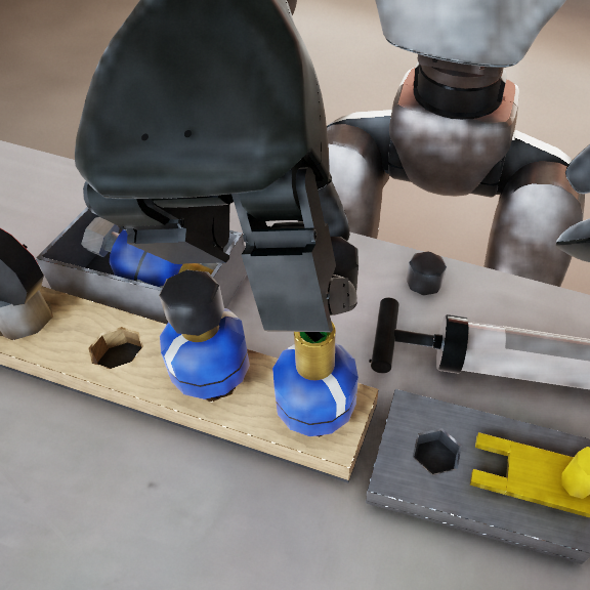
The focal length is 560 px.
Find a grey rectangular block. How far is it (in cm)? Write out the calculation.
Position in the image: (432, 445)
Endpoints: (476, 534), (508, 418)
Size in the image = sqrt((508 - 476)^2 + (534 - 418)^2) = 120 px
Actual size: about 7.2 cm
Distance from the camera = focal length * actual size / size in the image = 560 * 7.2 / 120 = 33.6 cm
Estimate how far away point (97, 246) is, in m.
0.39
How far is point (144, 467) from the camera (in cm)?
33.1
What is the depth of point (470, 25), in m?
0.47
